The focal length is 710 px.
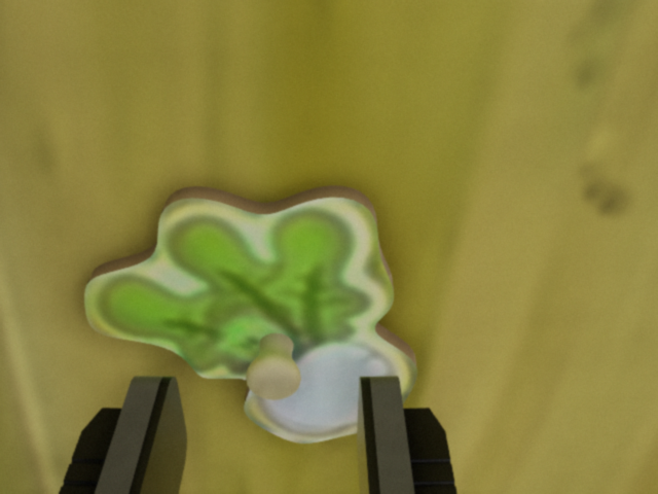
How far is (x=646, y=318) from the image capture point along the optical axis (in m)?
0.15

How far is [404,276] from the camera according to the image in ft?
0.46

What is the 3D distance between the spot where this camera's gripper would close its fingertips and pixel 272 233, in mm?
36

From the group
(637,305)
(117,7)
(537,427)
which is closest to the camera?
(117,7)

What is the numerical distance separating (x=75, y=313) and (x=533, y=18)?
105 millimetres

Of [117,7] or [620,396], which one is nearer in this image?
[117,7]

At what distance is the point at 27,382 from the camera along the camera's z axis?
16.0cm

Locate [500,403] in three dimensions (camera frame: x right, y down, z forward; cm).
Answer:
(4.0, 3.6, 16.4)

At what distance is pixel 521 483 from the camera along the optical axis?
7.16 inches

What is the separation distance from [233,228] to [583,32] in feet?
0.22

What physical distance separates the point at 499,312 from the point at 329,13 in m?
0.07

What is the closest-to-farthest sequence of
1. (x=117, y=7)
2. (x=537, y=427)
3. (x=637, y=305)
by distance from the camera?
1. (x=117, y=7)
2. (x=637, y=305)
3. (x=537, y=427)

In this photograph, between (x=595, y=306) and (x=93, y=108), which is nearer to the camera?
(x=93, y=108)

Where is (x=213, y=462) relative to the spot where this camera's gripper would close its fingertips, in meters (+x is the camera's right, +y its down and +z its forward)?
(-0.018, 0.021, 0.053)

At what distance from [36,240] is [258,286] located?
0.143 ft

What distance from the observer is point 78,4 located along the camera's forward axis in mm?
109

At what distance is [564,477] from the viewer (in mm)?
180

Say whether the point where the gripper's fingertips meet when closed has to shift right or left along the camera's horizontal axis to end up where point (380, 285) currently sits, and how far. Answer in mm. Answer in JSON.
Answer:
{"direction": "right", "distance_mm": 21}

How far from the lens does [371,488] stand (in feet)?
0.34

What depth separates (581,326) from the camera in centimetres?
14.9

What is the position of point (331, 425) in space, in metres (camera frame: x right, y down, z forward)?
(0.001, 0.041, 0.162)

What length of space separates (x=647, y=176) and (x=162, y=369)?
0.11m

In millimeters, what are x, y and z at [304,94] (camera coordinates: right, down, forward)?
(-4, -25, 118)

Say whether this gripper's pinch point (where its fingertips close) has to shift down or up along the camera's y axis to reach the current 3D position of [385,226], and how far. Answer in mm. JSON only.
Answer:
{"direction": "up", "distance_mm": 37}

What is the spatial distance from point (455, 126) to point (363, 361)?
0.06m

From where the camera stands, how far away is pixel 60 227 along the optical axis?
0.441ft

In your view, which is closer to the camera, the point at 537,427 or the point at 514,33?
the point at 514,33
